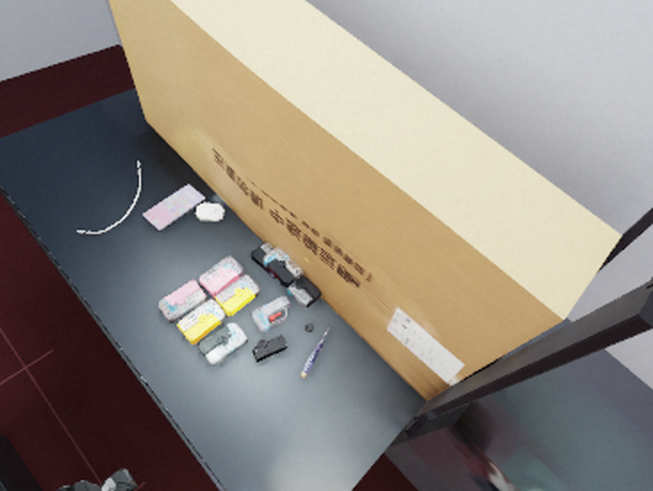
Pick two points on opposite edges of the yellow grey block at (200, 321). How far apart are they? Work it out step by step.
True size ≈ 9.0 cm
Opposite edges: (184, 334), (219, 307)
Size in the image = √((219 - 184)² + (334 - 307)²) = 44 px
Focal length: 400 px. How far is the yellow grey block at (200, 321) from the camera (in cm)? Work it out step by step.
Distance from the camera = focal length · true size / size in the image = 400 · 9.0 / 44 = 81.8 cm
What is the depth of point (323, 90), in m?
0.63
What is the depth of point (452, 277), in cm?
58.1
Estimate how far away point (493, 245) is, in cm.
52.2
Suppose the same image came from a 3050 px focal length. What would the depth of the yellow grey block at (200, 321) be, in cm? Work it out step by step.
Distance from the camera = focal length · true size / size in the image = 3050 · 9.0 / 44 = 623.9 cm
